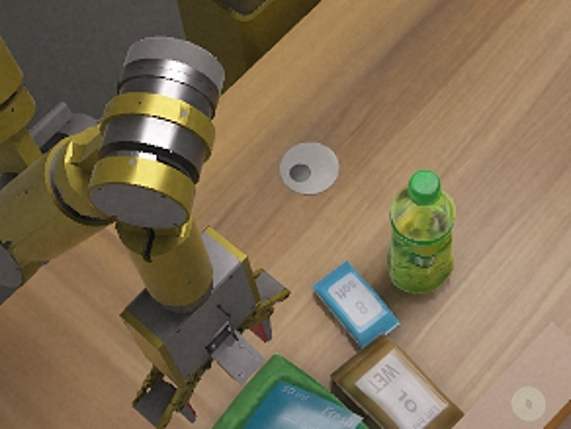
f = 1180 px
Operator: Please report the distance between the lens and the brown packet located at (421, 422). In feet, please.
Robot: around 3.8 feet
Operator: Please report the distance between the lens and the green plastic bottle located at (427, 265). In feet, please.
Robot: around 3.9 feet
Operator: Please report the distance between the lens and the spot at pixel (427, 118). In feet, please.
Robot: around 4.5 feet
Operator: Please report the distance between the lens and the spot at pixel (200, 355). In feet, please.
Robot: around 2.9 feet
